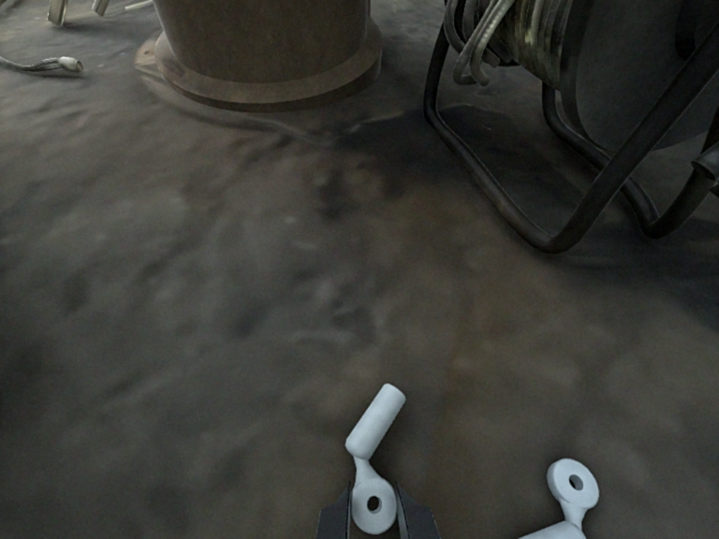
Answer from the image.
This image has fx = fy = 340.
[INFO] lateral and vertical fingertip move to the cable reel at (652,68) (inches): right: 7 and up: 10
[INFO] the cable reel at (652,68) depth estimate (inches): 9
